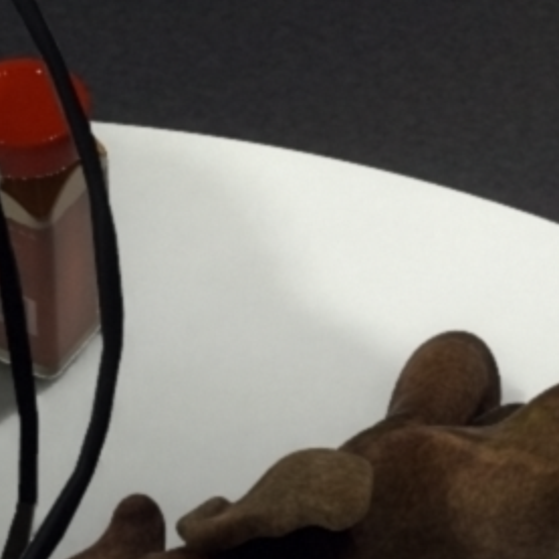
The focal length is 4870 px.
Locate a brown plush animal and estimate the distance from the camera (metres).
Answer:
(354,541), 1.565 metres

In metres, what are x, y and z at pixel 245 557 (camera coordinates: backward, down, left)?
(-1.551, 0.089, 0.011)

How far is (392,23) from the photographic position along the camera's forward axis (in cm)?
288.1

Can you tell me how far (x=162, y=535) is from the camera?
5.211ft

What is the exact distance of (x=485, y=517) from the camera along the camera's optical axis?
155.1 centimetres

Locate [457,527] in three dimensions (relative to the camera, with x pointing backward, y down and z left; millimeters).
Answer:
(-1557, 79, -57)

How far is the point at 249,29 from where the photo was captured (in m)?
2.876

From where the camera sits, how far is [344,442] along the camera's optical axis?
1595 mm

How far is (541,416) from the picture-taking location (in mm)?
1561

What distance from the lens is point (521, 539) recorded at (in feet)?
5.093

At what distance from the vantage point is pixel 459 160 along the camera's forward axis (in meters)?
2.801
